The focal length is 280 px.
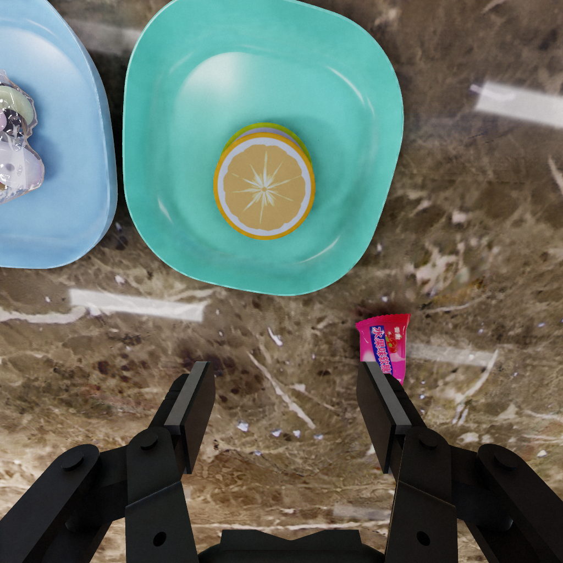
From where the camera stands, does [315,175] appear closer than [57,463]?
No

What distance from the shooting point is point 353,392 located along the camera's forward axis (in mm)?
213

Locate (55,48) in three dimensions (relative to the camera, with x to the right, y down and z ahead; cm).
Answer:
(-11.3, -11.6, 13.9)

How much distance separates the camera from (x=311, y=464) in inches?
9.42

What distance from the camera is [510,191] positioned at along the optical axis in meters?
0.164

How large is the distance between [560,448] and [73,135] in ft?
1.369

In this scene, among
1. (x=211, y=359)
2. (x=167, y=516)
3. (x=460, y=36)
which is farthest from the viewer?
(x=211, y=359)

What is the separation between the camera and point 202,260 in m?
0.170

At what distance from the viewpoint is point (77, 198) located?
16.3cm

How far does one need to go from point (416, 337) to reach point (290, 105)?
168 mm

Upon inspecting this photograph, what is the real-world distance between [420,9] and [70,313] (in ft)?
0.884

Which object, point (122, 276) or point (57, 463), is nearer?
point (57, 463)

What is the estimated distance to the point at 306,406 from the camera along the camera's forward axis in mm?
218

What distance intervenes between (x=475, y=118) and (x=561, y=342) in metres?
0.168

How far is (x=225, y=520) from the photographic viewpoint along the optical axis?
264 mm

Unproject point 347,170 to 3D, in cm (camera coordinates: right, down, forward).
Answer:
(3.7, -6.3, 15.8)

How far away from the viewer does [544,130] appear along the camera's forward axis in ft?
0.503

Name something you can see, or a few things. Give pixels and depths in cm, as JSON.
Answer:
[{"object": "orange citrus slice", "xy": [262, 204], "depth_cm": 13.9}]
